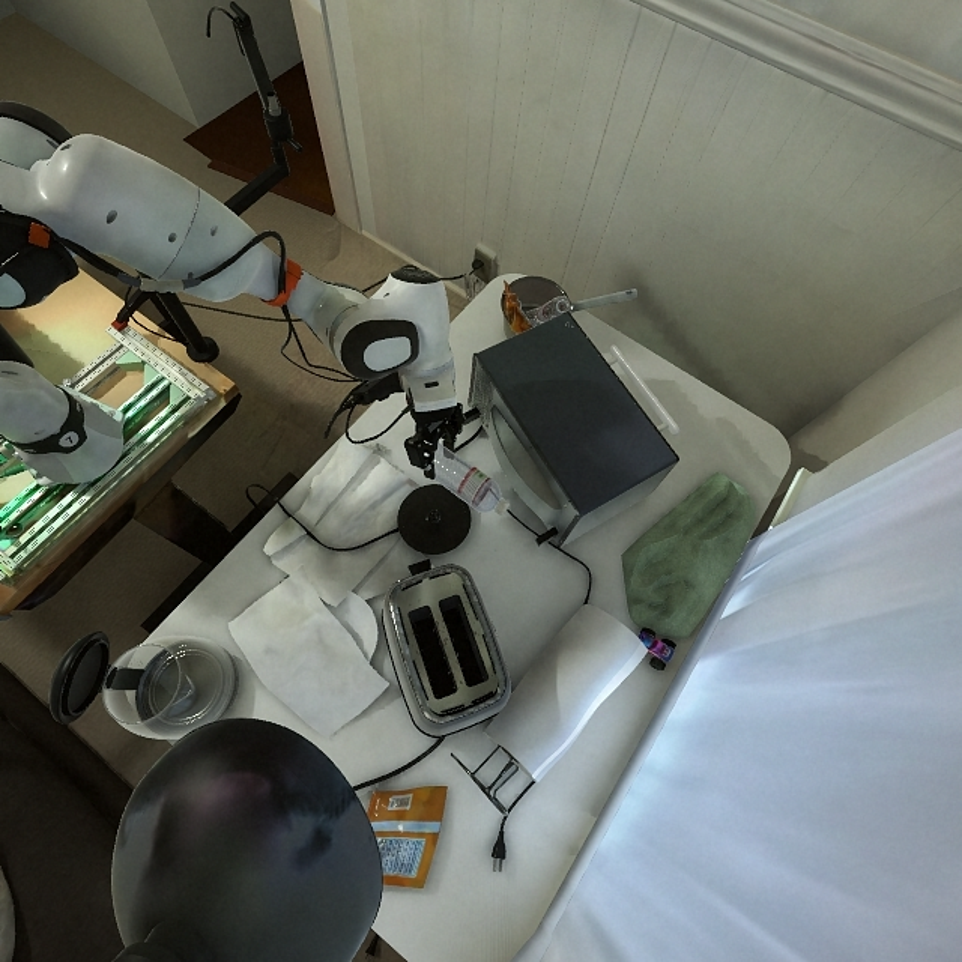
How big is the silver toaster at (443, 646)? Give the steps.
Physical size ≈ 26.3 cm
Edges: (416, 564), (470, 727)
Size in the image = √((470 - 416)² + (727 - 564)²) = 172 px
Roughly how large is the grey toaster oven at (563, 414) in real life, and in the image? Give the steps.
Physical size ≈ 38.1 cm
Edges: (515, 335), (623, 511)
Size in the image = √((623 - 515)² + (511 - 335)²) = 206 px
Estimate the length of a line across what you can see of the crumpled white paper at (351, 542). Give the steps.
Physical size ≈ 26.9 cm
Edges: (317, 590), (401, 473)
Size in the image = √((401 - 317)² + (590 - 473)²) = 144 px
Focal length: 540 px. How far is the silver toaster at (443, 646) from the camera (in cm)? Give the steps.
Depth = focal length × physical size / size in the image = 540 × 26.3 / 172 = 82.6 cm
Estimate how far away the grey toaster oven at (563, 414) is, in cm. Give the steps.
Depth = focal length × physical size / size in the image = 540 × 38.1 / 206 = 99.9 cm
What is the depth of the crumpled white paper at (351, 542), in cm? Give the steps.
Depth = focal length × physical size / size in the image = 540 × 26.9 / 144 = 100.9 cm
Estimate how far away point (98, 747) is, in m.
1.529
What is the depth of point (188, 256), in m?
0.563
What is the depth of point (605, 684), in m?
0.871
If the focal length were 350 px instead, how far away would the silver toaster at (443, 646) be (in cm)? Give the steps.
Depth = focal length × physical size / size in the image = 350 × 26.3 / 172 = 53.5 cm
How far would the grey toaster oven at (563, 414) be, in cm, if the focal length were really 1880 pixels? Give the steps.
Depth = focal length × physical size / size in the image = 1880 × 38.1 / 206 = 347.7 cm
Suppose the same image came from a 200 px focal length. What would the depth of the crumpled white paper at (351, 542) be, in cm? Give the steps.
Depth = focal length × physical size / size in the image = 200 × 26.9 / 144 = 37.4 cm
